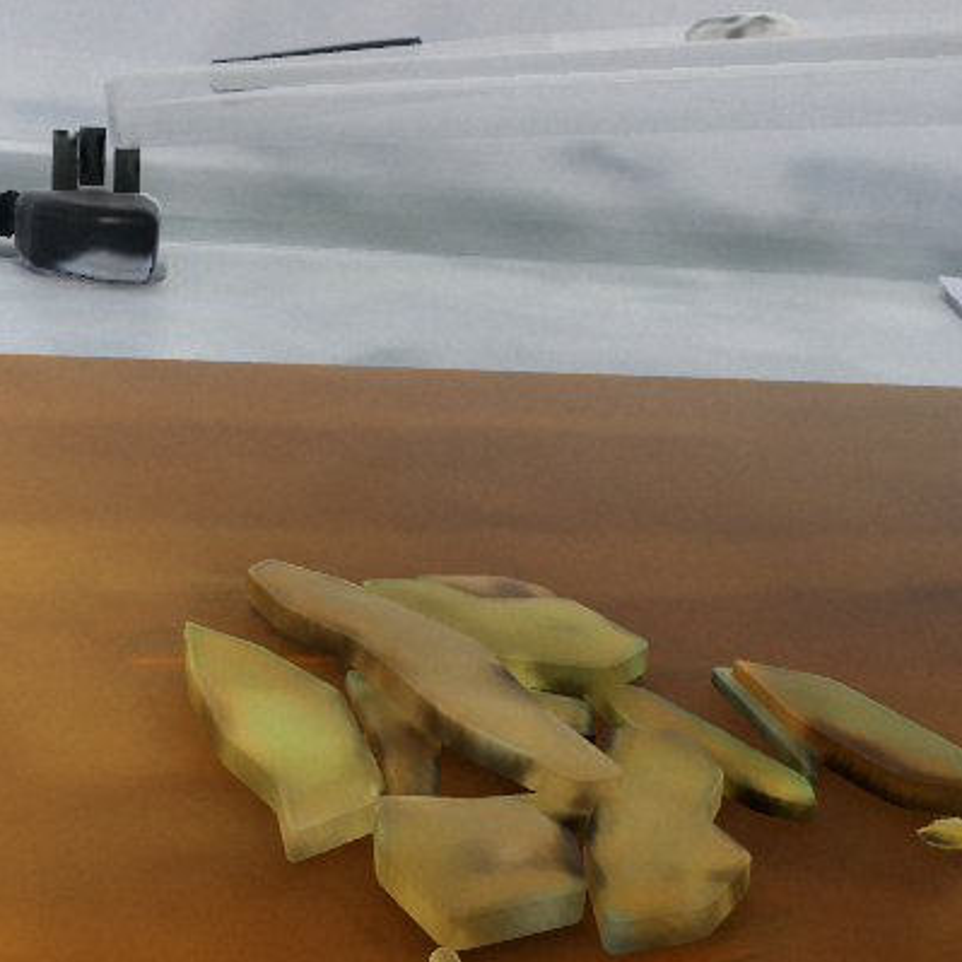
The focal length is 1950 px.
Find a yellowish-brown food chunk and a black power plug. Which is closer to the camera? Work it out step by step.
Yellowish-brown food chunk: at (681, 866), depth ≈ 17.1 cm
Black power plug: at (49, 242), depth ≈ 48.5 cm
Comparison: 17.1 < 48.5
Closer: yellowish-brown food chunk
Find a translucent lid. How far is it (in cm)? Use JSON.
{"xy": [808, 63], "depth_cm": 24.0}
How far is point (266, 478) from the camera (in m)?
0.276
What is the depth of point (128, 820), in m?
0.176
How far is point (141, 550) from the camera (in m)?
0.243
